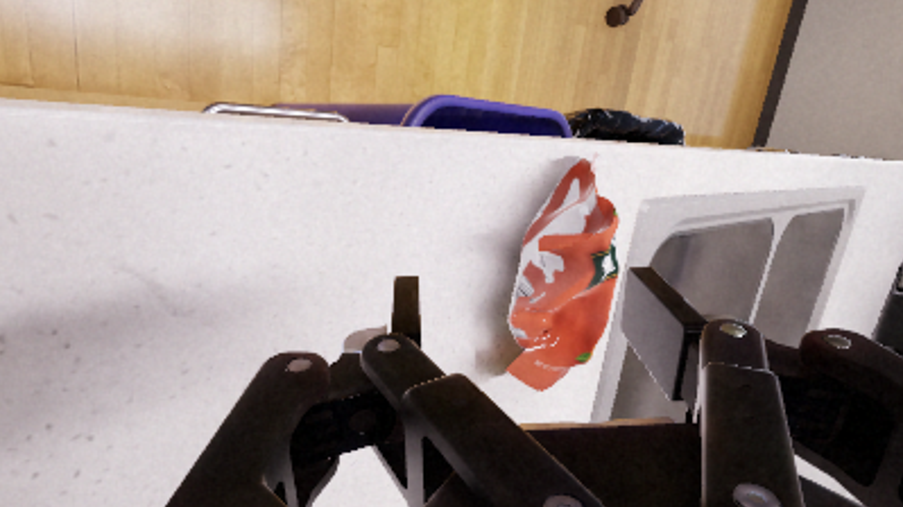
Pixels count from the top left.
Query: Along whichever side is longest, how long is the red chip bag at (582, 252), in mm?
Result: My estimate is 145 mm.
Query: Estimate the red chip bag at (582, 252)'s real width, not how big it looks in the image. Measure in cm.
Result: Probably around 6 cm.
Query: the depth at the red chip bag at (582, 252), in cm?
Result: It's 30 cm away.
